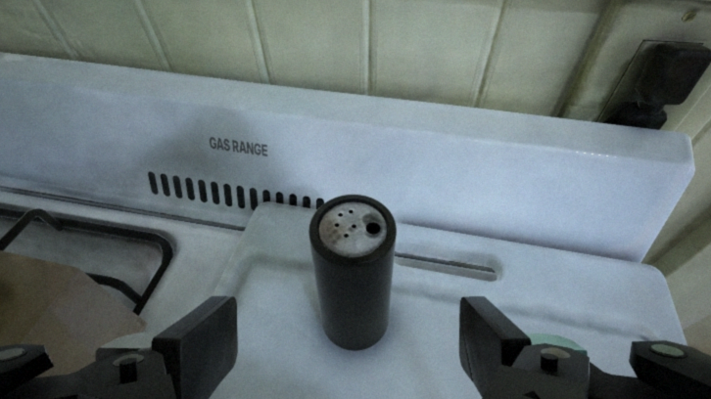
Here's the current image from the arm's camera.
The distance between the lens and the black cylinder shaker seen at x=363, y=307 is 18.1 cm.
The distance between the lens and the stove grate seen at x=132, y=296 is 28.2 cm.
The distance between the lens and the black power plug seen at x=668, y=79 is 22.4 cm.
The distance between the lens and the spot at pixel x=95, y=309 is 20.4 cm.
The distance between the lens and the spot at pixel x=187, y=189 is 31.3 cm.
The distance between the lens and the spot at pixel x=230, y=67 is 30.7 cm.
